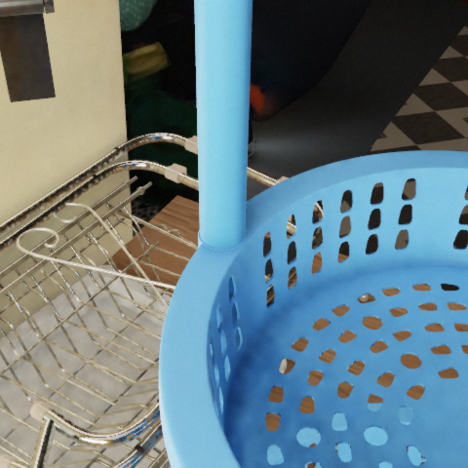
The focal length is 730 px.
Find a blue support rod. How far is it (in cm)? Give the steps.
Location: (229, 96)
Edges: (197, 124), (248, 124)
Size in pixels = 248 − 197 = 51 px
Real size ≈ 2.1 cm
Distance = focal length × real size ÷ size in pixels = 730 × 2.1 ÷ 51 = 30.1 cm
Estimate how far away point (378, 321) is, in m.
0.763
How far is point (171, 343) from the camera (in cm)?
28.9
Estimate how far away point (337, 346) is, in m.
0.375
